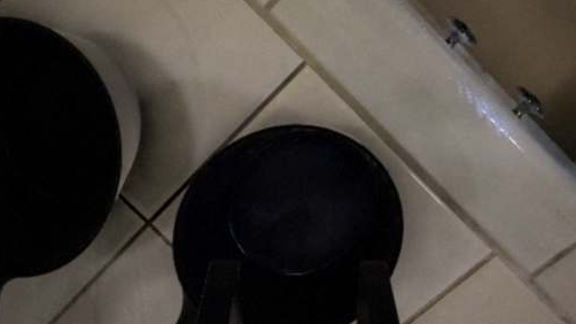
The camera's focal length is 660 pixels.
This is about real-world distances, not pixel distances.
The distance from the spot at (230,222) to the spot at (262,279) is 1 inch.
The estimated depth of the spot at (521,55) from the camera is 44 inches.
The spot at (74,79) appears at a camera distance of 11 inches.
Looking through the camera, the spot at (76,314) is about 12 inches away.
